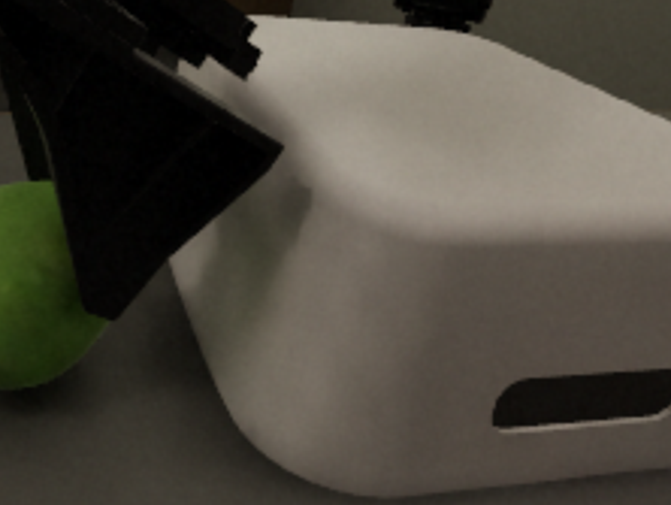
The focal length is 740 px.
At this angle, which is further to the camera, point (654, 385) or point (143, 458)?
point (654, 385)

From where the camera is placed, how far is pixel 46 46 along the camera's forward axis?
0.537ft

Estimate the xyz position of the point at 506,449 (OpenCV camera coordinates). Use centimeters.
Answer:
(5.3, 6.2, 24.6)

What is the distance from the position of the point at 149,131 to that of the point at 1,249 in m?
0.059

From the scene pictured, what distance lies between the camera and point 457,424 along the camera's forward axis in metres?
0.233

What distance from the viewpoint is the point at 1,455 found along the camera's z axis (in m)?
0.218

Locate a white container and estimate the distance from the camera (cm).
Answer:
[551,201], 22.2 cm

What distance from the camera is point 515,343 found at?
0.745 feet

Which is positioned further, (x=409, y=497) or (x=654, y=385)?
(x=654, y=385)

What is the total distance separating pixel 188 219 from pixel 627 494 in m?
0.173

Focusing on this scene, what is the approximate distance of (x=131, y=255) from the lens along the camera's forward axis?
0.217 meters

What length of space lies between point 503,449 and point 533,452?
0.012 m

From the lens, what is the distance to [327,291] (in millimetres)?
215

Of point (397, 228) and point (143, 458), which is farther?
point (143, 458)

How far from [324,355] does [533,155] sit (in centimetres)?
10.0

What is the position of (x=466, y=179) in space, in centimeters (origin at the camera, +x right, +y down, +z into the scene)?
(3.8, -2.2, 22.6)

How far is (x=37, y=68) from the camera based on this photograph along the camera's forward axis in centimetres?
16.4

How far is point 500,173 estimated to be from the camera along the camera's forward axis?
0.773ft
